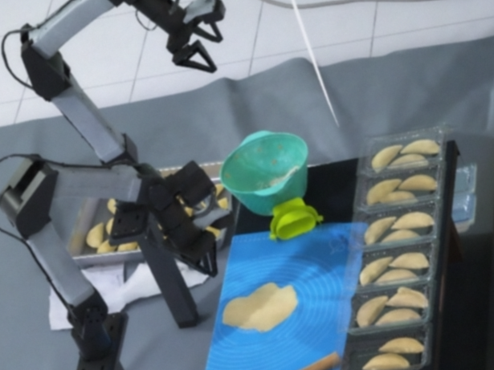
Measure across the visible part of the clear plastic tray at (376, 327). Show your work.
Physical span ≈ 19.1 cm
Edges: (335, 327), (431, 327)
Apparent span = 431 − 335 = 96 px
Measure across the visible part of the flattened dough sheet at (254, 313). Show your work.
Physical span ≈ 14.6 cm
Edges: (229, 325), (296, 294)
Apparent span = √((296 − 229)² + (325 − 294)²) = 74 px
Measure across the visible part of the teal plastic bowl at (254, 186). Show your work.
Physical span ≈ 18.6 cm
Edges: (241, 201), (302, 139)
Apparent span = √((302 − 241)² + (201 − 139)²) = 87 px
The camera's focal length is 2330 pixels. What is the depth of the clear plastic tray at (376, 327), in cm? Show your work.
Depth = focal length × physical span ÷ apparent span = 2330 × 19.1 ÷ 96 = 463.6 cm
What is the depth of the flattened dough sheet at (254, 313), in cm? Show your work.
Depth = focal length × physical span ÷ apparent span = 2330 × 14.6 ÷ 74 = 459.7 cm
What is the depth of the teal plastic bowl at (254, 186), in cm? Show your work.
Depth = focal length × physical span ÷ apparent span = 2330 × 18.6 ÷ 87 = 498.1 cm
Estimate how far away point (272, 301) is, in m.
4.599
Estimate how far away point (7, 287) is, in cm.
528.2
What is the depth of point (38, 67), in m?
4.527
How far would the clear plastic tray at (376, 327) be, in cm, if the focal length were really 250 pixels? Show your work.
Depth = focal length × physical span ÷ apparent span = 250 × 19.1 ÷ 96 = 49.7 cm
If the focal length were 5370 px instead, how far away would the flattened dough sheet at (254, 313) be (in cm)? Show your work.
Depth = focal length × physical span ÷ apparent span = 5370 × 14.6 ÷ 74 = 1059.5 cm
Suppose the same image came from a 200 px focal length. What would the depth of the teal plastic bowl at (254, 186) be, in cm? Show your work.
Depth = focal length × physical span ÷ apparent span = 200 × 18.6 ÷ 87 = 42.8 cm
